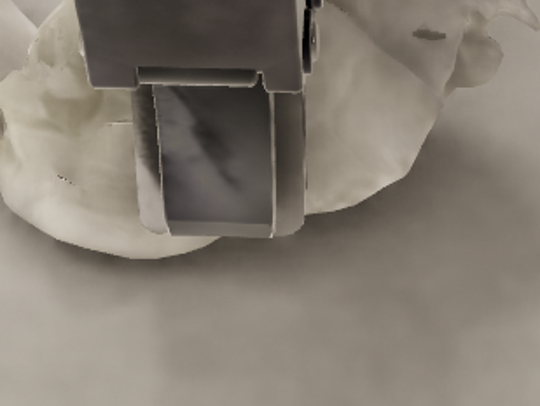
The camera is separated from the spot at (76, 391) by 45.0 cm.
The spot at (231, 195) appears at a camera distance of 44.8 cm.
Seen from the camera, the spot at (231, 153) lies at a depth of 44.3 cm.
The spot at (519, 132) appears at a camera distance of 50.1 cm.
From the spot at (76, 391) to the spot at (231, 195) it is 3.1 cm.
